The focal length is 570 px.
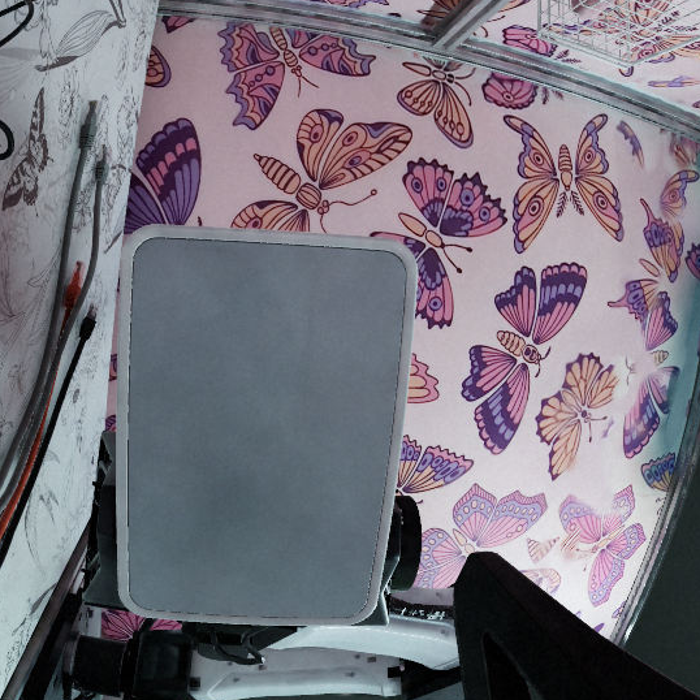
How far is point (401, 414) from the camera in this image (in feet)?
0.438

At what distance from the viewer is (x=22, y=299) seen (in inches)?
13.31

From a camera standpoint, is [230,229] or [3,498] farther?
[3,498]

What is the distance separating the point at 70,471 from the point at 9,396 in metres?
0.228

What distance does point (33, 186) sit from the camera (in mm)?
323

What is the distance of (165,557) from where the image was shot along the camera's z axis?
0.422ft

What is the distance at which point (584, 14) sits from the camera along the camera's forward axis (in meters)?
0.294

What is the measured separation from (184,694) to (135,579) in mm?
433

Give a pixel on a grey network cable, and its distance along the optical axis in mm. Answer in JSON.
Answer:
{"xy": [91, 109], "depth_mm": 396}

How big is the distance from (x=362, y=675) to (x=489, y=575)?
0.446 metres

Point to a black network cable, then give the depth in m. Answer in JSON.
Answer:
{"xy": [90, 323], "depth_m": 0.509}

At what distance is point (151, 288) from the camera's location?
0.118 m

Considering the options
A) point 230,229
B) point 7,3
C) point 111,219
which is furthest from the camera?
point 111,219

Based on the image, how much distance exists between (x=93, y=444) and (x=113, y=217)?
0.897 feet

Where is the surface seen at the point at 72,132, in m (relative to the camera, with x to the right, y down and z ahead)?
(-0.212, -0.170, 0.383)

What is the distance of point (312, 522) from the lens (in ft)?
0.439

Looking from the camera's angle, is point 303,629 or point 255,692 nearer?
point 303,629

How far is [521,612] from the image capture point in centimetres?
8.1

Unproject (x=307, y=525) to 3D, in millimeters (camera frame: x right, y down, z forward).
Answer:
(-9, 42, 134)
